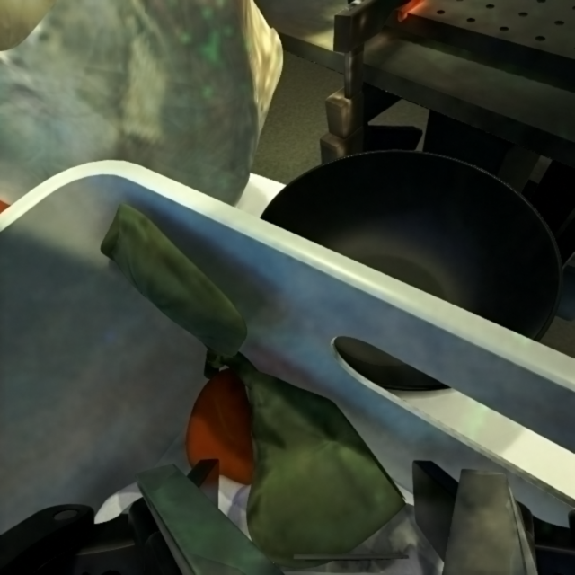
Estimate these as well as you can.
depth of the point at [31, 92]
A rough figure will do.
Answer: Around 13 cm.
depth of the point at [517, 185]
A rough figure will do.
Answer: Around 37 cm.
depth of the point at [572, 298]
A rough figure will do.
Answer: Around 25 cm.
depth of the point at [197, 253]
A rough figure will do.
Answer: Around 13 cm.
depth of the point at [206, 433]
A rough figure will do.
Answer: Around 17 cm.
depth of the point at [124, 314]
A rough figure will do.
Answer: Around 16 cm.
